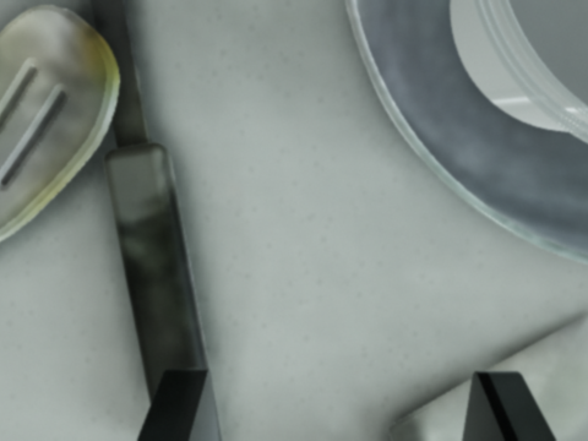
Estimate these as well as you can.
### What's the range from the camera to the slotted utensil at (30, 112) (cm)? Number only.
19.1

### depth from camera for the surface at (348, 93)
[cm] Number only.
19.6

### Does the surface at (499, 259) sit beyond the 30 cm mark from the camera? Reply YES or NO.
NO

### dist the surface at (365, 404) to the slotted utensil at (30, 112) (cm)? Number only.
16.9

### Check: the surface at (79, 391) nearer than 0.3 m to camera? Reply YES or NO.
YES

